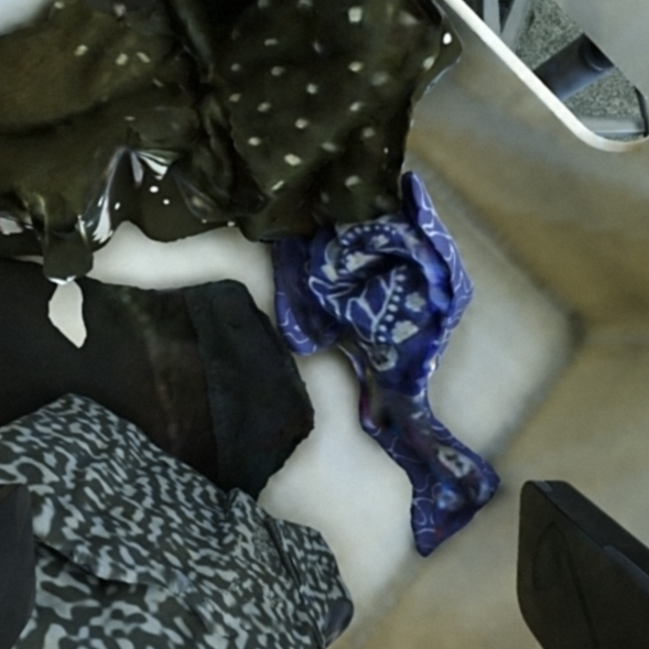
Q: How far off is the point at (636, 640) from whoever took this picture?
A: 6.7 centimetres
Q: How far off is the blue patterned cloth located at (418, 276) from whoever took this picture?
A: 25.0 centimetres
Q: How far off is the point at (526, 136) from whoever took this picture?
A: 24.4 centimetres
